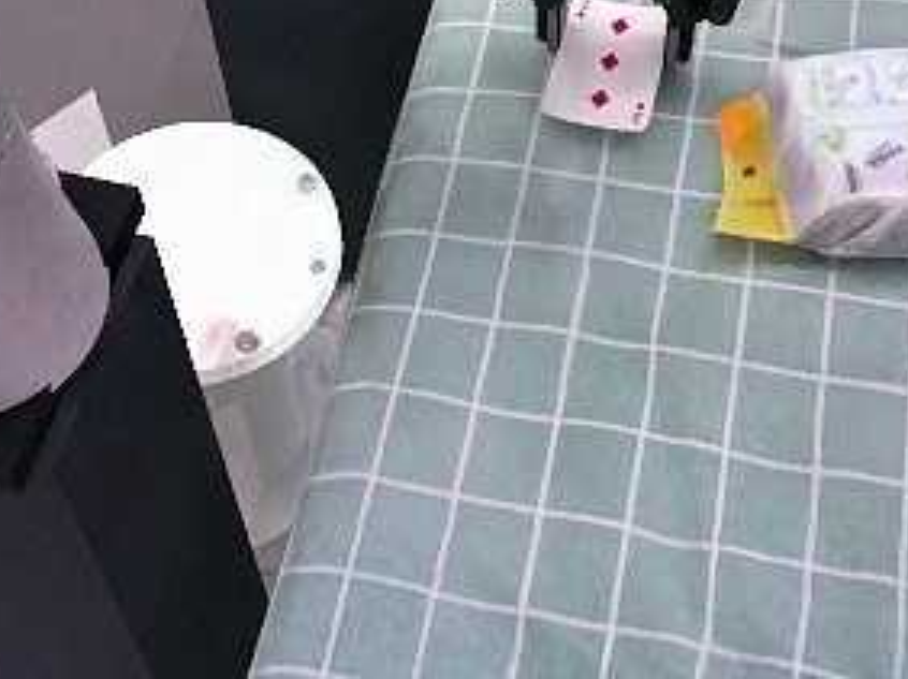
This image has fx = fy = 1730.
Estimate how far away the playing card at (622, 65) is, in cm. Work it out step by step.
Physical size ≈ 5.4 cm
Opposite edges: (557, 53), (659, 73)
Size in pixels = √((659 - 557)² + (73 - 53)²) = 104 px
Distance = focal length · physical size / size in pixels = 1730 · 5.4 / 104 = 89.8 cm
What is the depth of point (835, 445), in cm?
77.6
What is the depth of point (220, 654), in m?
1.169
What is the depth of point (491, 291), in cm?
85.4
